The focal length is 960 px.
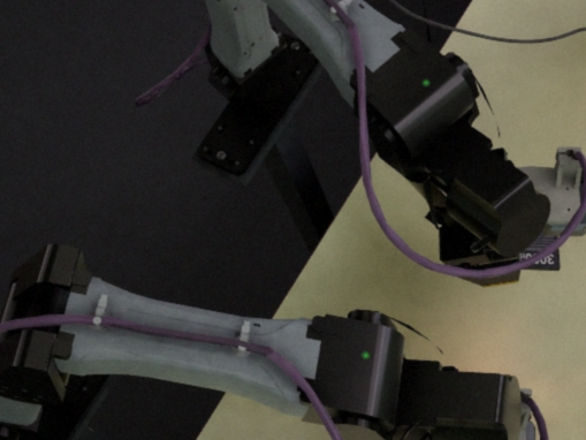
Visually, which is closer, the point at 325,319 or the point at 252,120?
the point at 325,319

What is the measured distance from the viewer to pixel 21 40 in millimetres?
2406

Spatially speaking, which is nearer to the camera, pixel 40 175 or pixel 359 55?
pixel 359 55

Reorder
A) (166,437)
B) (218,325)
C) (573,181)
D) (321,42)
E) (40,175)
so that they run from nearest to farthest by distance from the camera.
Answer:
(218,325) → (321,42) → (573,181) → (166,437) → (40,175)

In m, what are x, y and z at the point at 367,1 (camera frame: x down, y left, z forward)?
(-0.504, -0.173, 2.221)

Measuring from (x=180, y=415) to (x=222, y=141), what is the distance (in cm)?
84.6

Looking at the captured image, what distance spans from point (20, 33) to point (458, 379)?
197.9 cm

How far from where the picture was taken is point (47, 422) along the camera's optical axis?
1.031m

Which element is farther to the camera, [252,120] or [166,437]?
[166,437]

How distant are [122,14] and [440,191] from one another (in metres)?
1.748

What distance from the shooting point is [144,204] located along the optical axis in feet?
6.921

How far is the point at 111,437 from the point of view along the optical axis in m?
1.887

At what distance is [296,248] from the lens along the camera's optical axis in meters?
1.979

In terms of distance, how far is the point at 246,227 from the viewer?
2.027m

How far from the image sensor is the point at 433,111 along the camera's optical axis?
714 mm

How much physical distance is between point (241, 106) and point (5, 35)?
1.460 m

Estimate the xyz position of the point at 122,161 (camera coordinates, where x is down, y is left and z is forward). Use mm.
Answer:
(-131, 383, 2173)

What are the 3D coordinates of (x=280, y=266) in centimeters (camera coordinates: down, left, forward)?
(9.5, 2.6, 196.9)

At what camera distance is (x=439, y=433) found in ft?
2.358

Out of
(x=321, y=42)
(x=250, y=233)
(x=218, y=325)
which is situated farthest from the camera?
(x=250, y=233)

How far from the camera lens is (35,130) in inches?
89.32

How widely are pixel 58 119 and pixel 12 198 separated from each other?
0.719 feet

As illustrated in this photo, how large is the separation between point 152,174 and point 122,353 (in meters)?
1.502
